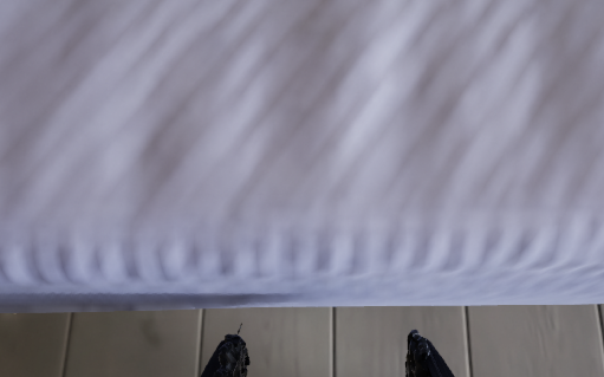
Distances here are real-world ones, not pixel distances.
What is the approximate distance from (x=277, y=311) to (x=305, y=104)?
501 millimetres

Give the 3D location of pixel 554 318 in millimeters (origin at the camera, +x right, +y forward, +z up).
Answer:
(297, 562, -152)

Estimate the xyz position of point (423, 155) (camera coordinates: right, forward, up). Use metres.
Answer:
(0.025, 0.096, 0.007)

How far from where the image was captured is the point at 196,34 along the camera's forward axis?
103 mm

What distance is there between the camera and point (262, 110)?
3.89 inches

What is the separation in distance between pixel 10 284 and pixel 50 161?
0.03m

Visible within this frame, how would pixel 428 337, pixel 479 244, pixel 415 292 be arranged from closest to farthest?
pixel 479 244 < pixel 415 292 < pixel 428 337

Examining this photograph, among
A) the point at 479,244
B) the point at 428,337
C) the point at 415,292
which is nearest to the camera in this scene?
the point at 479,244

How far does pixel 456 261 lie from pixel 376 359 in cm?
49.7

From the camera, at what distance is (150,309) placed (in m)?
0.13

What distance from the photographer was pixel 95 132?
0.10 m

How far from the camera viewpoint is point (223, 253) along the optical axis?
94 millimetres

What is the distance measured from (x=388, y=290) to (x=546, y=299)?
0.05 m

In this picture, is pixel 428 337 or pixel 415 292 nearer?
pixel 415 292

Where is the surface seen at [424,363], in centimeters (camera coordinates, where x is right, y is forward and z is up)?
(2.5, 9.9, -3.6)

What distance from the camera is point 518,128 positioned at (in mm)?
98

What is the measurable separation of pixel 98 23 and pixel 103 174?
3.4 cm

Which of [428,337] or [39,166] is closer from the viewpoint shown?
[39,166]

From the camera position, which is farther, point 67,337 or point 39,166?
point 67,337

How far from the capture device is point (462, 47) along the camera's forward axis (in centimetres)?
10.2

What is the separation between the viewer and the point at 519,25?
0.10 metres

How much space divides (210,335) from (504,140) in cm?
52.4

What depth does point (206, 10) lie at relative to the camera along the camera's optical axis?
0.10 m
